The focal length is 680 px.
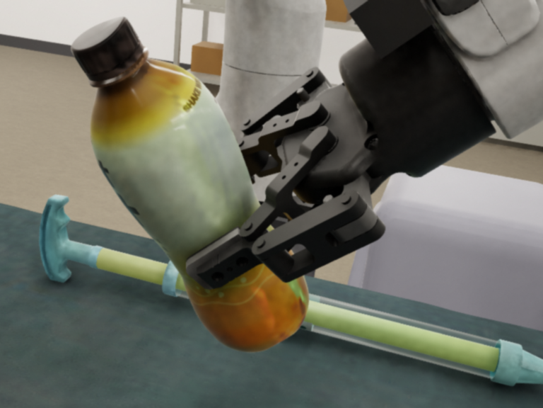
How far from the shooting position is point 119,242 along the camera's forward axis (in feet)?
2.183

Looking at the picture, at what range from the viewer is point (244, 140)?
405 millimetres

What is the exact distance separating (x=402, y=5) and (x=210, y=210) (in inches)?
5.38

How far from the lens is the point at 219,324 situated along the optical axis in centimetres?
39.6

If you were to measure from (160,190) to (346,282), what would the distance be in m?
1.857

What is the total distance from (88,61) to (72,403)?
0.795 ft

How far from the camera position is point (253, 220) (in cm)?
34.5

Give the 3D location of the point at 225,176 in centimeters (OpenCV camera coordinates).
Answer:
(-2.3, -1.4, 34.4)

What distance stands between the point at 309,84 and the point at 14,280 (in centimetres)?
32.8

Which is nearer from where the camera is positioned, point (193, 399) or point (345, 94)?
point (345, 94)

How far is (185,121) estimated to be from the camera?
32.3 cm

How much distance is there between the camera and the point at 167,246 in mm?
365

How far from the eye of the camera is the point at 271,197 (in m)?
0.343

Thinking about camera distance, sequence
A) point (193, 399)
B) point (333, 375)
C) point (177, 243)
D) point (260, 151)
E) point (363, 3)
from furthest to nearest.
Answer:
1. point (333, 375)
2. point (193, 399)
3. point (260, 151)
4. point (177, 243)
5. point (363, 3)

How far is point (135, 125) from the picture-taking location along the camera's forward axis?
0.317 metres

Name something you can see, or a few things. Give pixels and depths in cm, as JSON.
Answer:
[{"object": "long toy", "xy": [476, 360], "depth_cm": 50.7}]

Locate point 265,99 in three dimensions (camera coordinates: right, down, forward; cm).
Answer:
(-0.7, -11.3, 74.0)

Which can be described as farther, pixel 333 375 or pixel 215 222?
pixel 333 375
